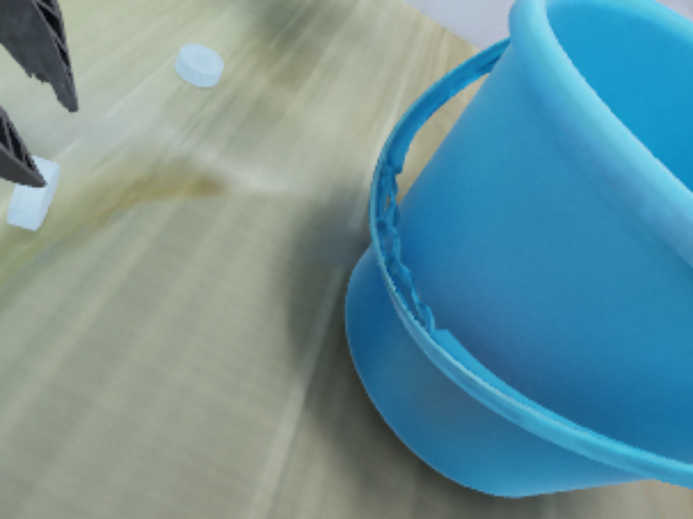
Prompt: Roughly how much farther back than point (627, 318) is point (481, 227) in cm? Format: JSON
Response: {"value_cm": 3.0}

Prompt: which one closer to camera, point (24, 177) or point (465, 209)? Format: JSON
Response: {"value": "point (24, 177)"}

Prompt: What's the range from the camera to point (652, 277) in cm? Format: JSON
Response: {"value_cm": 16.4}

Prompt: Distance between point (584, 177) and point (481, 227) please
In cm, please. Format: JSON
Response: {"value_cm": 4.3}

